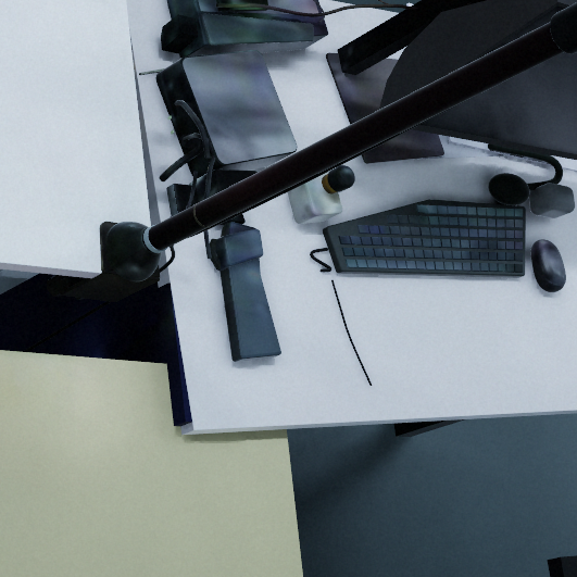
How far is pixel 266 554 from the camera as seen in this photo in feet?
6.350

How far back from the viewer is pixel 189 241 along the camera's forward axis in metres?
1.966

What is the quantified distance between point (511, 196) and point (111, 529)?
0.859 metres

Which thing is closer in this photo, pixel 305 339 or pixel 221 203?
pixel 221 203

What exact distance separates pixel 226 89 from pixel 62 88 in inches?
9.24

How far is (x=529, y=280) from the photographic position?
237.8 cm

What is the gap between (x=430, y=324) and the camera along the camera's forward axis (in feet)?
7.246

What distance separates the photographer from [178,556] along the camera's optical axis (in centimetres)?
185.0

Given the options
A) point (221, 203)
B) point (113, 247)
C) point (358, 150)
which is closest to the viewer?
point (358, 150)

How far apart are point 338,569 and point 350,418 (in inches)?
37.67

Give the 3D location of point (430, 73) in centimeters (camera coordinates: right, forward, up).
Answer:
(17.7, 201.3, 26.7)

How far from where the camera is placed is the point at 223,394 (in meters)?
1.931

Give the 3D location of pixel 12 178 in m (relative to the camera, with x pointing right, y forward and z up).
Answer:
(-0.303, 1.775, 0.120)

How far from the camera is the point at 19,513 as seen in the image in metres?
1.729

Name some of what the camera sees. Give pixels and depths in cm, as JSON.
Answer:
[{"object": "small computer", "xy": [239, 89], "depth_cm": 201.9}, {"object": "keyboard", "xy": [483, 233], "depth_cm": 231.7}, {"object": "mouse", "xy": [546, 263], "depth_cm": 237.4}, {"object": "dark elongated block", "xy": [236, 245], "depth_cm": 197.9}]

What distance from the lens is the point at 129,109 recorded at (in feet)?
6.287

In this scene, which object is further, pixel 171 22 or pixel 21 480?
pixel 171 22

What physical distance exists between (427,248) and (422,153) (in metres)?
0.148
